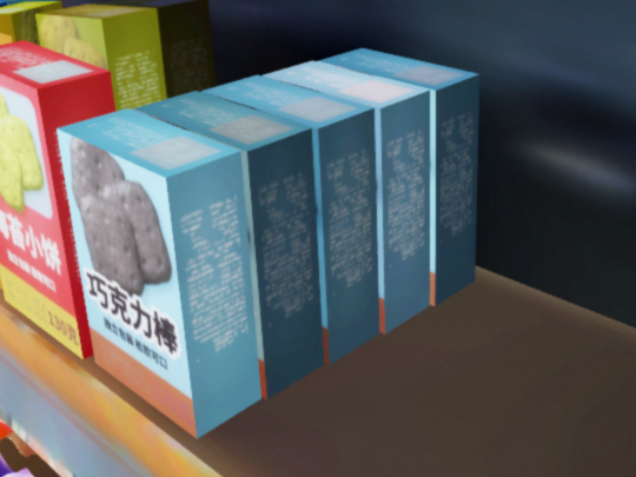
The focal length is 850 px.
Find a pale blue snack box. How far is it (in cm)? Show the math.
Location: (295, 348)
Edge pixels: (211, 95), (322, 342)
Apparent span = sqrt((322 - 211)^2 + (342 - 95)^2) = 271 px
Real span ≈ 14.2 cm
Distance from the camera = focal length * real span / apparent span = 850 * 14.2 / 271 = 44.5 cm
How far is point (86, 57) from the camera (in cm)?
54.7
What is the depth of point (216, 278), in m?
0.39
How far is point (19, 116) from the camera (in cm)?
43.1
